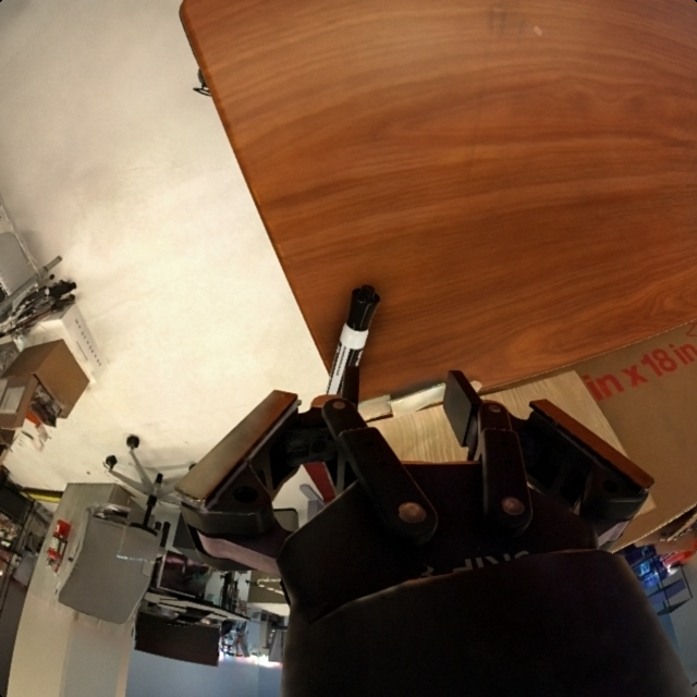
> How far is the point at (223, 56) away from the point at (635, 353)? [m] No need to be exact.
It's about 0.41 m.
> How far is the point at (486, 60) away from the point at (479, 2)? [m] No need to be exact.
It's about 0.04 m.
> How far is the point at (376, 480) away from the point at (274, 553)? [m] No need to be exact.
It's about 0.03 m.
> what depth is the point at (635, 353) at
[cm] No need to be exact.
Close to 25 cm.
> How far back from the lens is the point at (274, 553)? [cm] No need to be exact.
7 cm or so.
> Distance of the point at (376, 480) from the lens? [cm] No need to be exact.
8 cm.
